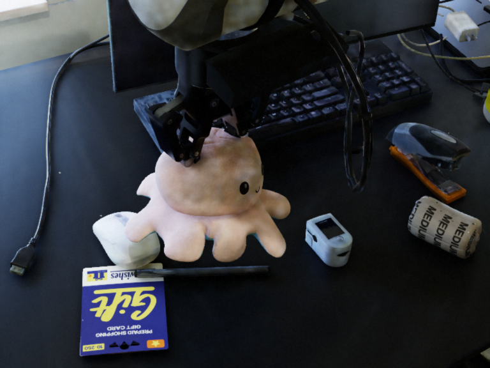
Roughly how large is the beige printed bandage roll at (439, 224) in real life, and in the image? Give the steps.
Actual size: about 8.8 cm
Opposite edges: (412, 211), (477, 242)
Size in the image = sqrt((477 - 412)^2 + (242 - 211)^2) = 72 px
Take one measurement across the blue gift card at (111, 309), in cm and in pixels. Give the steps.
Actual size: about 9.1 cm
Opposite edges: (81, 312), (165, 306)
Size in the image = sqrt((165 - 81)^2 + (312 - 306)^2) = 84 px
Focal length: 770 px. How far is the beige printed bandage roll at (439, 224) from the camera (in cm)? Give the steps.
Depth = focal length * actual size / size in the image = 770 * 8.8 / 72 = 94.1 cm
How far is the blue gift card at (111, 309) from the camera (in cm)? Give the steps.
Depth = focal length * actual size / size in the image = 770 * 9.1 / 84 = 83.4 cm
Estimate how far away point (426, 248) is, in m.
0.950
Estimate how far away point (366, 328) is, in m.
0.848
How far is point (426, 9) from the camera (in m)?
1.198
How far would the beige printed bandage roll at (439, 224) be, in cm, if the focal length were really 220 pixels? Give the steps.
Depth = focal length * actual size / size in the image = 220 * 8.8 / 72 = 26.9 cm
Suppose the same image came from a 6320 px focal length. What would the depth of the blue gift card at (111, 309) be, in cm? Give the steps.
Depth = focal length * actual size / size in the image = 6320 * 9.1 / 84 = 684.7 cm
